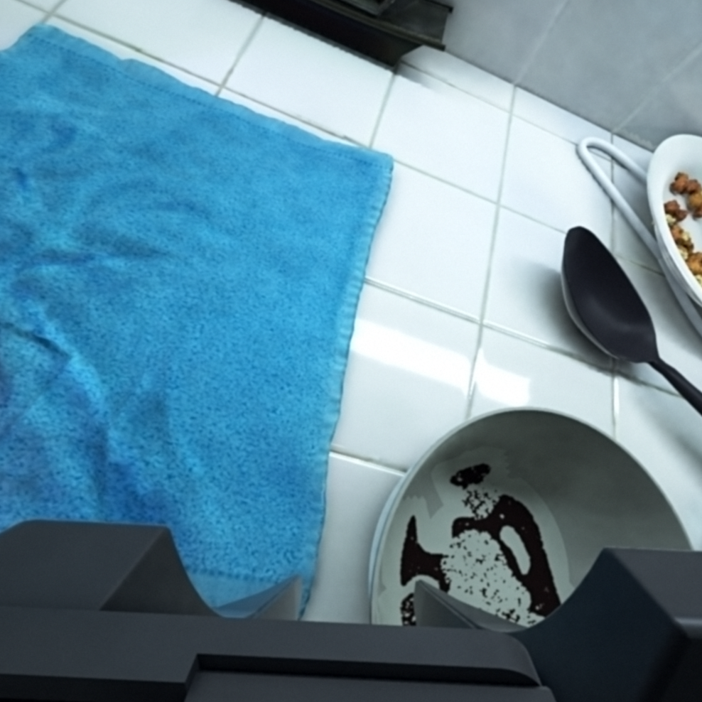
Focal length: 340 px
How far from the camera would you say pixel (43, 69) is? No need to be exact. Don't use digits.
twenty-two centimetres
If I'm looking through this camera, how far away is the black serving spoon at (627, 318)? No need to be exact. Don't use digits.
twenty-six centimetres
Distance of pixel (389, 303) from the lens? No need to be exact. Don't use digits.
twenty-three centimetres
Tell me the distance from the viewpoint to pixel (106, 527). No need to be exact. Don't use digits.
four centimetres
